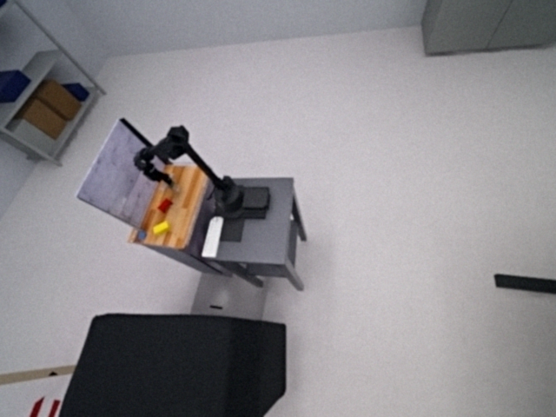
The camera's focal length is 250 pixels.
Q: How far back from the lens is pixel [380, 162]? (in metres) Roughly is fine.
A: 1.8m.
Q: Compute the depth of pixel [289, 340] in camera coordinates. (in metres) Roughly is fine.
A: 1.4m.
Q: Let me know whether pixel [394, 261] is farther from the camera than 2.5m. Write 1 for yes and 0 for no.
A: 0
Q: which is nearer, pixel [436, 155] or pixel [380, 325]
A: Pixel [380, 325].
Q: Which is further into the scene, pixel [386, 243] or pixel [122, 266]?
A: Pixel [122, 266].
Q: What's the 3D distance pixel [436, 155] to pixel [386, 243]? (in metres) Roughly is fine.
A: 0.8m.
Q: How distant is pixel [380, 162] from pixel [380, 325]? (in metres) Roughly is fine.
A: 1.1m.
